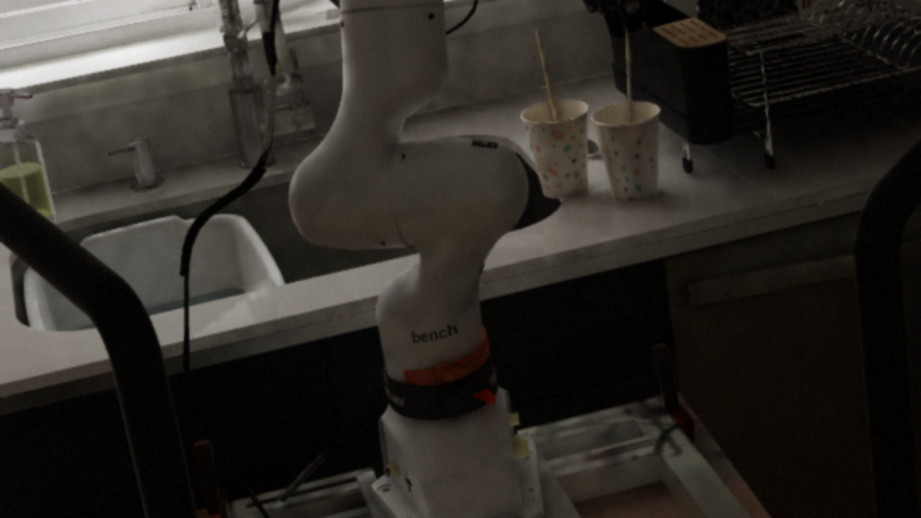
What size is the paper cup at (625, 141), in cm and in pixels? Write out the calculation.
Real size ≈ 13.2 cm
Endpoints: (625, 102), (625, 202)
Size in the image = 202 − 102 = 100 px
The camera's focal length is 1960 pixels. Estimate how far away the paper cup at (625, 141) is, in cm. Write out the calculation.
Depth = focal length × real size / size in the image = 1960 × 13.2 / 100 = 258.7 cm
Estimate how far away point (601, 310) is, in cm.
245.0
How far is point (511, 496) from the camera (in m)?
2.05
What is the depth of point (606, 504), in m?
2.16
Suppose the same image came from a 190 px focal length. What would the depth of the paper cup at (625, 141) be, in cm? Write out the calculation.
Depth = focal length × real size / size in the image = 190 × 13.2 / 100 = 25.1 cm
